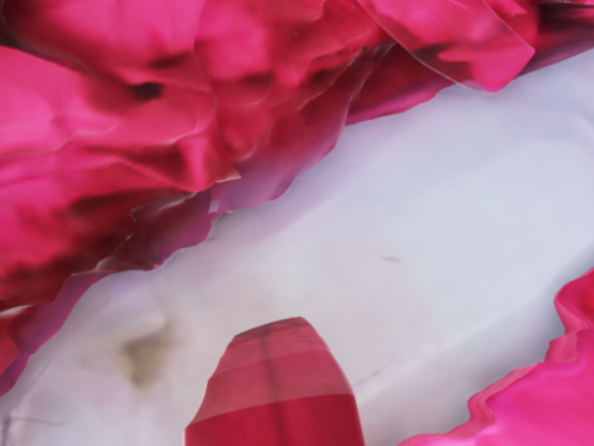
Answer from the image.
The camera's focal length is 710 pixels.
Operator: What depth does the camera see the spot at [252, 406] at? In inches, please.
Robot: About 4.0 in
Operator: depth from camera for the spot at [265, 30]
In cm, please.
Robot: About 21.6 cm
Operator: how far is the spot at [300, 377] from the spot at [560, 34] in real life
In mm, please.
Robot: About 188 mm
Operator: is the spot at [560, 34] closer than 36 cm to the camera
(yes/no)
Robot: Yes
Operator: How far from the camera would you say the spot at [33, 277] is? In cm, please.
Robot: About 21.0 cm
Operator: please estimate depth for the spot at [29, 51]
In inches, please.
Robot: About 7.7 in
